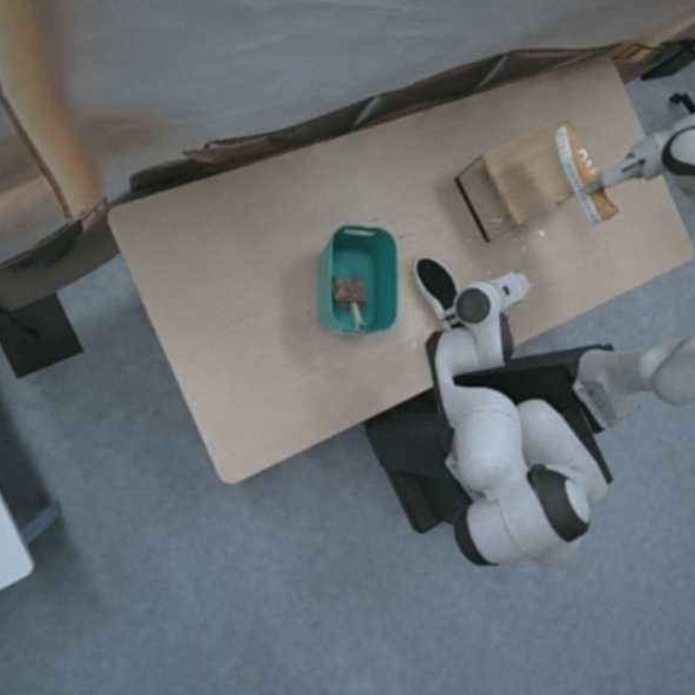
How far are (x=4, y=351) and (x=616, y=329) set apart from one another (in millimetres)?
2447

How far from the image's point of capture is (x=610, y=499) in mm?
2542

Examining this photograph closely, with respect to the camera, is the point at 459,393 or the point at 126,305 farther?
the point at 126,305

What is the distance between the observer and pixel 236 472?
53.72 inches

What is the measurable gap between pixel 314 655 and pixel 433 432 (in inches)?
41.66

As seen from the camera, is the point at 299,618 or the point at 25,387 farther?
the point at 299,618

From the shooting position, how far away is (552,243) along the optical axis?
170.7 centimetres

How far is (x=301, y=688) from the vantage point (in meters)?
2.066

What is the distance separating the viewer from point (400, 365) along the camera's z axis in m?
1.519

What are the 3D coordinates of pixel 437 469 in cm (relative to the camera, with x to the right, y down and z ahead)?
(24.9, 33.8, 164.3)

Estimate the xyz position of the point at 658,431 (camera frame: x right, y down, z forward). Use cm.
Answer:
(139.8, 37.5, 266.2)

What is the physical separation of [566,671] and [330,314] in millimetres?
1959

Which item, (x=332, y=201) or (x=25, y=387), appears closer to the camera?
(x=332, y=201)

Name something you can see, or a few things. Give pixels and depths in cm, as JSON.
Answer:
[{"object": "green basket", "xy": [372, 269], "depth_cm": 152.0}, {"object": "small stand", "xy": [517, 165], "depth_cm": 150.4}, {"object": "shoe", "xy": [597, 203], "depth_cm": 135.9}, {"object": "brush", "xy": [349, 288], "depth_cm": 145.8}]

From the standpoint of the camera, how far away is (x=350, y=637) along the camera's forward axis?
7.016 ft

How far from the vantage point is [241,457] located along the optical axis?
1.372 metres

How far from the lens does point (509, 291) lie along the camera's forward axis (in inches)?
49.58

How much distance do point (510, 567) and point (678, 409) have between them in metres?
1.104
